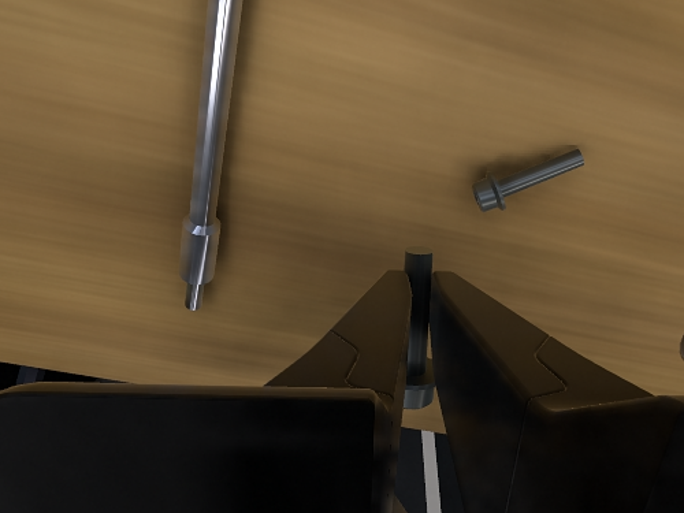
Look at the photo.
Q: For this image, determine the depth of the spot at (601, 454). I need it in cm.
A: 4.3 centimeters
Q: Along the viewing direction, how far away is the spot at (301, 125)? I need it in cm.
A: 16.1 centimeters
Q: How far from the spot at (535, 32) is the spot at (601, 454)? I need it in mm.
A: 125 millimeters
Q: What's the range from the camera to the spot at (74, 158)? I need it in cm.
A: 17.2 centimeters
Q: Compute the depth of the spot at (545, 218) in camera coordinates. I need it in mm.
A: 178 millimeters
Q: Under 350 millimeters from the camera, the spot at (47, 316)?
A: yes
